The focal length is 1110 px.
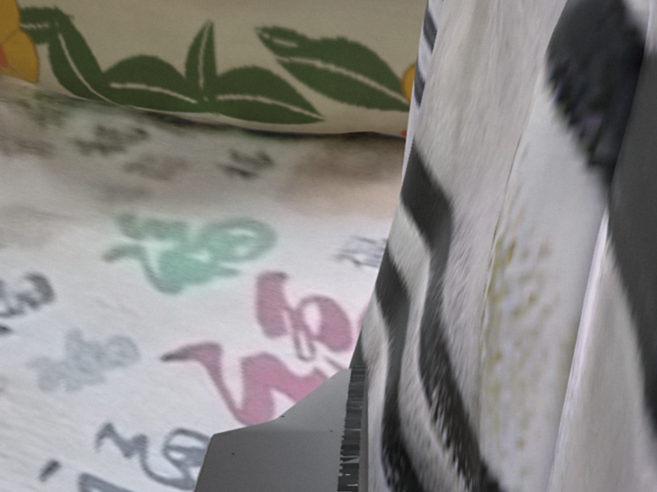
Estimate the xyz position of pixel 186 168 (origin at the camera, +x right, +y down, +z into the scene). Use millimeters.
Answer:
(-138, -75, 1093)

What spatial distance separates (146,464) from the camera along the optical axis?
27.91 inches

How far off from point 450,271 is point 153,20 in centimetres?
108.8

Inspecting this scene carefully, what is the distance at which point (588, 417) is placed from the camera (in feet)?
0.236

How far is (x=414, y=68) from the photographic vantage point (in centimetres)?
104.5

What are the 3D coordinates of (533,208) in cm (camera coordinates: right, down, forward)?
(1.5, -0.3, 8.1)

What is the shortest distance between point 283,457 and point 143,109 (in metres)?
1.148

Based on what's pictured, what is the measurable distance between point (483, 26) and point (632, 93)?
68 millimetres

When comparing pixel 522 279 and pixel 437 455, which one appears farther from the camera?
pixel 437 455

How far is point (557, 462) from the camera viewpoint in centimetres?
8.8

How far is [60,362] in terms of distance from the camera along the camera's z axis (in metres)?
0.818

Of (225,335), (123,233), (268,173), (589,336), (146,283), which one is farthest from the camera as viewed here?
(268,173)

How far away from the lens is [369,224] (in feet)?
3.197

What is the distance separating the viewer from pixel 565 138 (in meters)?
0.078

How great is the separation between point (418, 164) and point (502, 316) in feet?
0.228

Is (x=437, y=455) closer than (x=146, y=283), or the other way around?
(x=437, y=455)

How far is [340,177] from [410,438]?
943 mm

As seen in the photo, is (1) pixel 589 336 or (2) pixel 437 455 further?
(2) pixel 437 455

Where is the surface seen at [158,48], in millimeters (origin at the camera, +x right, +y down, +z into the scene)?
(-176, -204, 1165)

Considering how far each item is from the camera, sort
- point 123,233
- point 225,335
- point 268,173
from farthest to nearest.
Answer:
point 268,173 > point 123,233 > point 225,335

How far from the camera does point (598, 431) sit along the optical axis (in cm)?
6.7

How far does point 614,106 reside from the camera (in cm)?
7.6

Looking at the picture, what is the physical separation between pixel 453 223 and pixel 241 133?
103.6 cm
